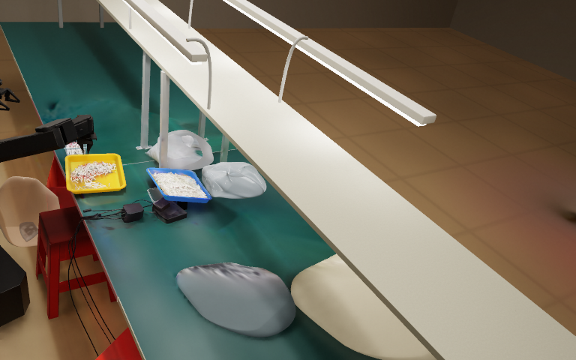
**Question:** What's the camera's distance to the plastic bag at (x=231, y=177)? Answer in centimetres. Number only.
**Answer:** 243

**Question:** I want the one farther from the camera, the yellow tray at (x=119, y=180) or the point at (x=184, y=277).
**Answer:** yellow tray at (x=119, y=180)

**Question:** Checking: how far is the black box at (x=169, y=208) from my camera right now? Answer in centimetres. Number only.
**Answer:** 237

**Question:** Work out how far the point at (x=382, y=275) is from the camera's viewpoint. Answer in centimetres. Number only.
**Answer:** 135

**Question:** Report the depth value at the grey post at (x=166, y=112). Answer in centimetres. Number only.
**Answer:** 245

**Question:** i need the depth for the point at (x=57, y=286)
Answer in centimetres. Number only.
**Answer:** 262

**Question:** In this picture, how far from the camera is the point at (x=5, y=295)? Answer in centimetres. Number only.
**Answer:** 248

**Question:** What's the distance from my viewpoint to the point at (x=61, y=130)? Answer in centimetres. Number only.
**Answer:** 222

